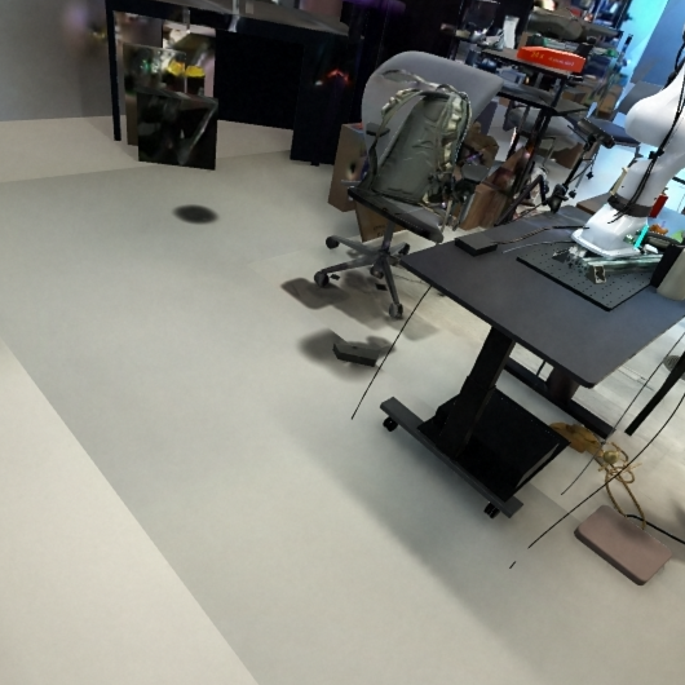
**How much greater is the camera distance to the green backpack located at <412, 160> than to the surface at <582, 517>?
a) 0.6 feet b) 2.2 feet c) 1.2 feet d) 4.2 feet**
b)

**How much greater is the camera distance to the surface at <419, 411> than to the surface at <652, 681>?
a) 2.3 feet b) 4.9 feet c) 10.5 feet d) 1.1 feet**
a)

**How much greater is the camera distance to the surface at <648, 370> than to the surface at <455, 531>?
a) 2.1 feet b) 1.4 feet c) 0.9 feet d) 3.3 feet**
d)

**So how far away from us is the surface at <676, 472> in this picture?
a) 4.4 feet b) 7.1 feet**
b)

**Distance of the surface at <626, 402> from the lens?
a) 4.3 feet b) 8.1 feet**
b)

